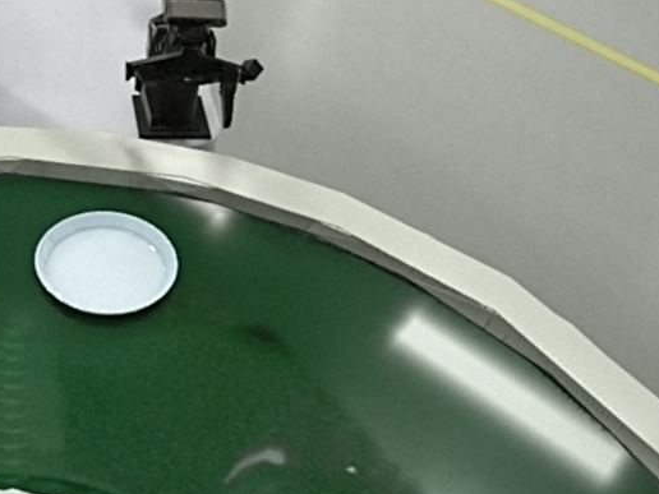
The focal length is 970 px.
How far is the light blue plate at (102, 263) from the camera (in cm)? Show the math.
Actual size ≈ 17.9 cm
Opposite edges: (36, 263), (177, 263)
Apparent size = 177 − 36 = 141 px
Depth = focal length × actual size ÷ apparent size = 970 × 17.9 ÷ 141 = 123.1 cm
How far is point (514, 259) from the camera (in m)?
2.60
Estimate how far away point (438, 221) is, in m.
2.67
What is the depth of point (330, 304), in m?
1.26
